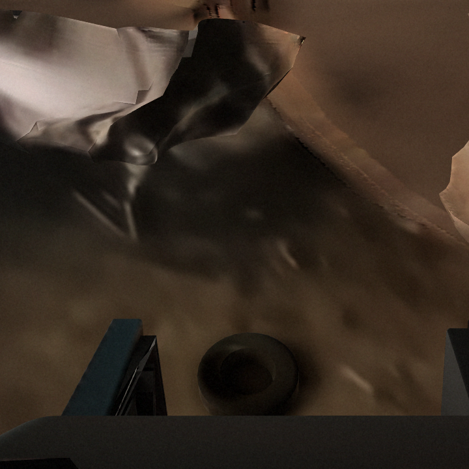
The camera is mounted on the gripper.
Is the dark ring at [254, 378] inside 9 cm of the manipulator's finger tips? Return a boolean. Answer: False
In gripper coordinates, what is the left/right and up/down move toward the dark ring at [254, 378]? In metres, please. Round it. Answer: Shift 0.01 m left and 0.07 m down.
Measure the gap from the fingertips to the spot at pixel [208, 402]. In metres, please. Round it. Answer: Around 0.12 m to the spot at pixel [208, 402].
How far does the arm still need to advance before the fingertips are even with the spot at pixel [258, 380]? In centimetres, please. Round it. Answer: Around 11 cm to go.
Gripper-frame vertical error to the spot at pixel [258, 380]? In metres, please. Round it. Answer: It's 0.07 m down.
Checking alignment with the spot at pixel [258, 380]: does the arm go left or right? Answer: From what I can see, left.
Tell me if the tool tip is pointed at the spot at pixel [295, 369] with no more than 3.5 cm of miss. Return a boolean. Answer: False
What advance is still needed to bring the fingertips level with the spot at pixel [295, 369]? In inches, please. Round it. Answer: Around 4 in forward.
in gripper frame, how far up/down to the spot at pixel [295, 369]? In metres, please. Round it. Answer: The gripper should go 0.06 m down.
